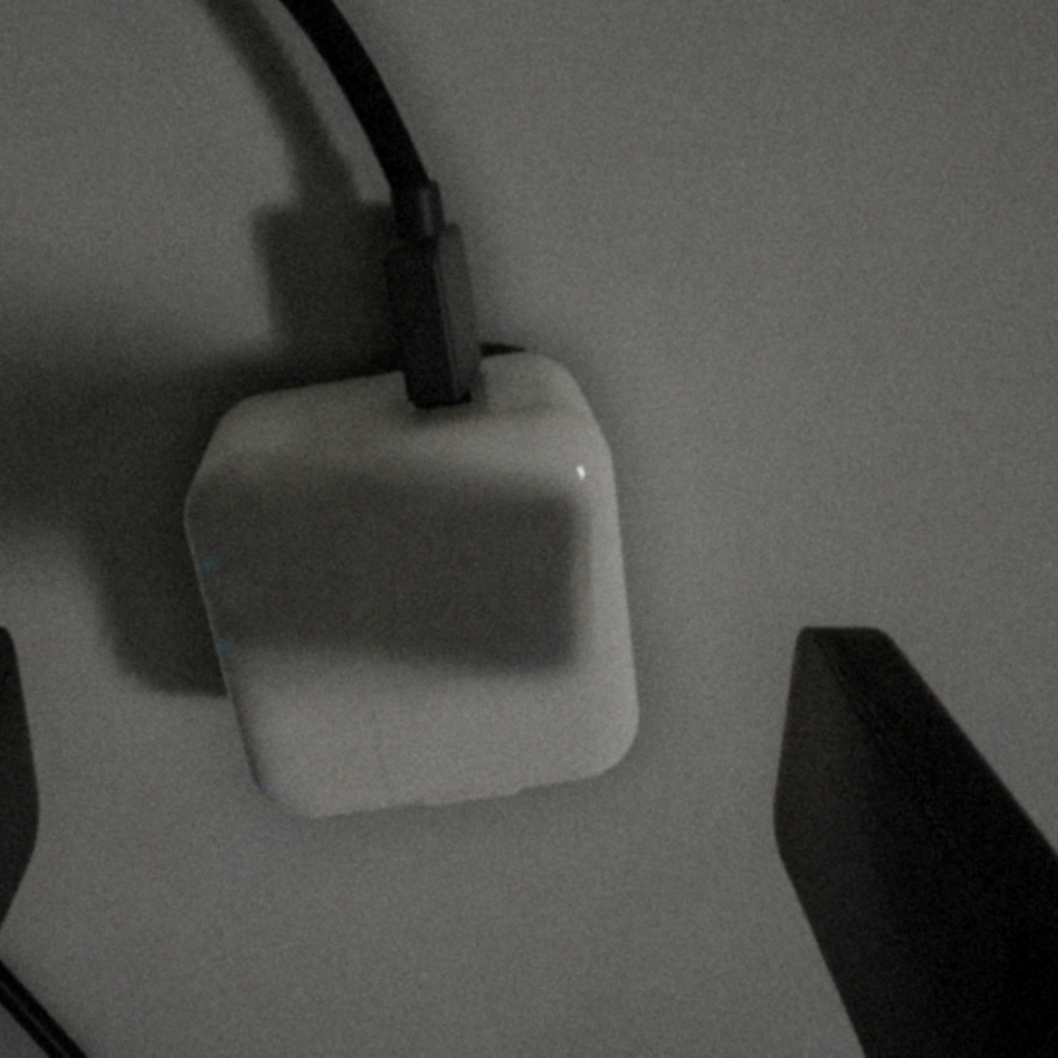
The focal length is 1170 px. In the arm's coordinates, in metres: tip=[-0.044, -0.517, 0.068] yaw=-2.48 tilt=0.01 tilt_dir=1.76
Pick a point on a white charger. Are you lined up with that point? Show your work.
White charger: pixel (306, 518)
Going straight down, the gripper lands at: (403, 593)
Gap right in the picture ≈ -0.010 m
Gap up in the picture ≈ 0.009 m
Picture right, in the arm's axes = (cos(yaw), sin(yaw)) = (cos(-2.48), sin(-2.48)) = (-0.789, -0.614)
Picture up, in the arm's axes = (-sin(yaw), cos(yaw)) = (0.614, -0.789)
Move = gap right × picture right + gap up × picture up = -0.010 × (-0.789, -0.614) + 0.009 × (0.614, -0.789) = (0.013, -0.001) m
Goal = tip + move = (-0.044, -0.517) + (0.013, -0.001) = (-0.031, -0.518) m
Distance to move = √(0.013² + (-0.001)²) = 0.013 m
Lined up (within 0.02 m)? 0.013 < 0.02, so yes
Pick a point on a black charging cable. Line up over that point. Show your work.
Black charging cable: pixel (368, 106)
Going straight down, the gripper lands at: (403, 593)
Gap right in the picture ≈ -0.003 m
Gap up in the picture ≈ 0.047 m
Picture right, in the arm's axes = (cos(yaw), sin(yaw)) = (cos(-2.48), sin(-2.48)) = (-0.789, -0.614)
Picture up, in the arm's axes = (-sin(yaw), cos(yaw)) = (0.614, -0.789)
Move = gap right × picture right + gap up × picture up = -0.003 × (-0.789, -0.614) + 0.047 × (0.614, -0.789) = (0.031, -0.035) m
Goal = tip + move = (-0.044, -0.517) + (0.031, -0.035) = (-0.013, -0.552) m
Distance to move = √(0.031² + (-0.035)²) = 0.047 m
Already lined up (within 0.02 m)? 0.047 ≥ 0.02, so no
